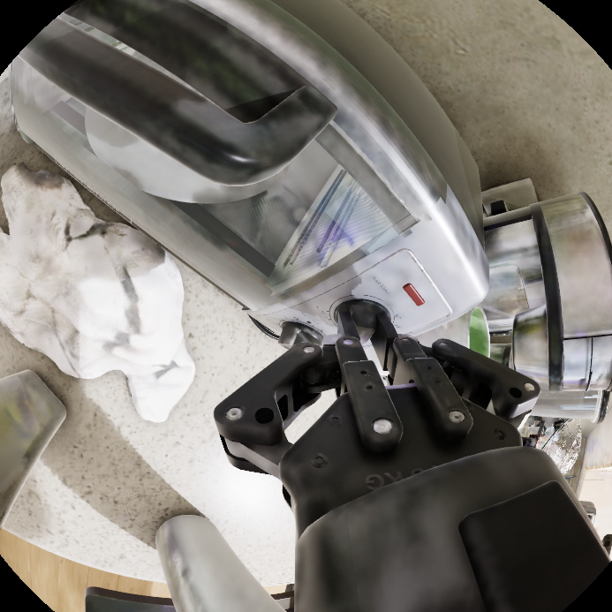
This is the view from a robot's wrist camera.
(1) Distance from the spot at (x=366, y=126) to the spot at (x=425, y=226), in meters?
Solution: Just about 0.056 meters.
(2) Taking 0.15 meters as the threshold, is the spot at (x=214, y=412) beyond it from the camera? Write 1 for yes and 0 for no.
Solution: 0
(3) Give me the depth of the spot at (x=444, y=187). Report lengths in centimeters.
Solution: Depth: 11.9 centimeters.
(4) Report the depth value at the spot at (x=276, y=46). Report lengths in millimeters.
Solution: Looks like 70 millimeters.
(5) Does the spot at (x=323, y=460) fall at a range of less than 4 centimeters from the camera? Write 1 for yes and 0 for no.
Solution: 0
